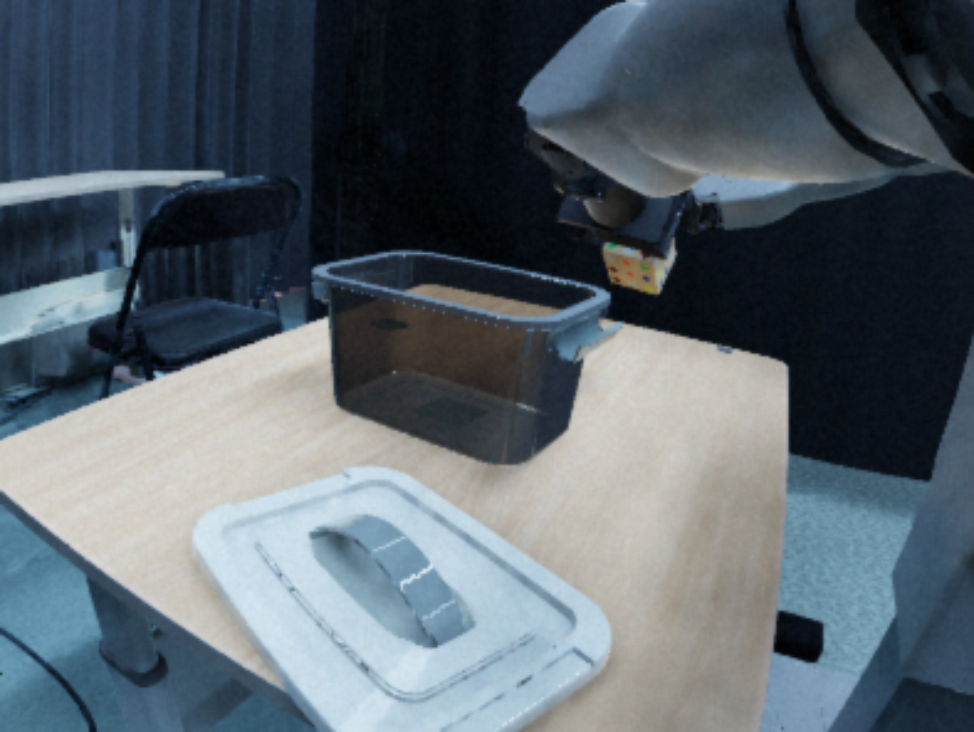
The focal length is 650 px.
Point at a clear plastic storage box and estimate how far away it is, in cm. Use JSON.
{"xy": [480, 322], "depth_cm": 46.9}
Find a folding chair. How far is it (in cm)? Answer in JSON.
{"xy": [156, 327], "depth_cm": 131.8}
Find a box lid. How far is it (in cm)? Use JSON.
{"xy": [399, 612], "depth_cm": 34.4}
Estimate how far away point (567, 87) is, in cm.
33.8
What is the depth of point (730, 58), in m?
0.181
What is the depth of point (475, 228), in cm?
191.1
